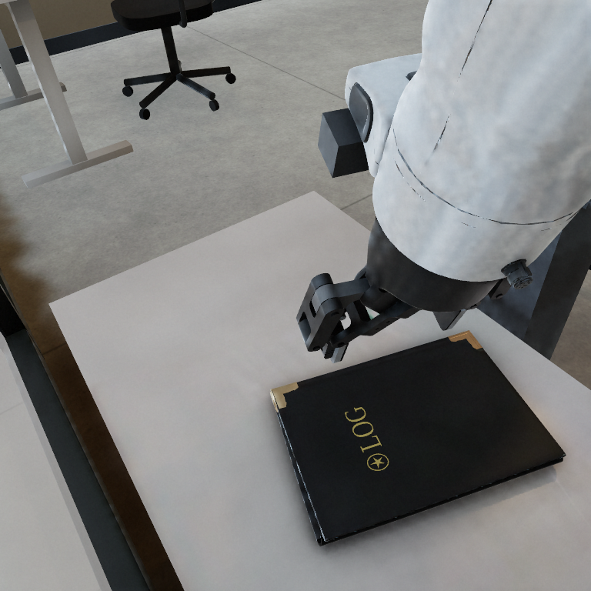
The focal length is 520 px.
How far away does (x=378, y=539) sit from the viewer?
41.4 centimetres

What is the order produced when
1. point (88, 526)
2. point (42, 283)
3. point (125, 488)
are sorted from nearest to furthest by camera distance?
point (88, 526)
point (125, 488)
point (42, 283)

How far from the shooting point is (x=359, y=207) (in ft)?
6.693

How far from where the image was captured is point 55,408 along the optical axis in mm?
1262

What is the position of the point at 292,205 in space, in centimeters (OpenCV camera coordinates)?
(-0.4, -13.2, 76.4)

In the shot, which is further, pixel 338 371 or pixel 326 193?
pixel 326 193

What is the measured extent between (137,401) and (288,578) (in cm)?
22.8

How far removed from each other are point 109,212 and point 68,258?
0.300m

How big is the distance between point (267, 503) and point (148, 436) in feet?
0.440

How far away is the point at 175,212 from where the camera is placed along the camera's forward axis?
2092 millimetres

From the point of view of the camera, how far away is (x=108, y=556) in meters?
1.000

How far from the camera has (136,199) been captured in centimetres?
218.1

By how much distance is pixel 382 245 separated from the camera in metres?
0.269

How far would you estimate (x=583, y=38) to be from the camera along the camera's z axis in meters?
0.133

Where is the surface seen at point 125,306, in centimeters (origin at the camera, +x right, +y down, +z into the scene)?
(-20.4, 1.3, 62.8)

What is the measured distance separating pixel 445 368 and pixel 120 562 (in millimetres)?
809

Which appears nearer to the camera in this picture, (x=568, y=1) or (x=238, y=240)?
(x=568, y=1)
